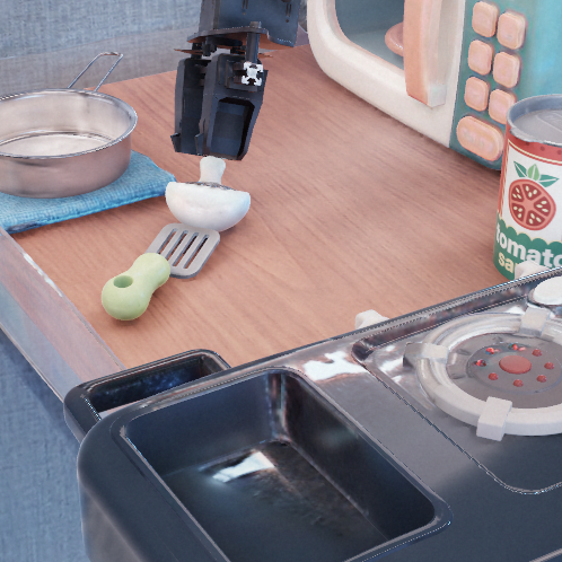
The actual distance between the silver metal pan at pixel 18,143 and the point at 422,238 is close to 25 centimetres.
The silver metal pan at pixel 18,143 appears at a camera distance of 80 centimetres.
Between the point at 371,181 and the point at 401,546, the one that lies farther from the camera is the point at 371,181.
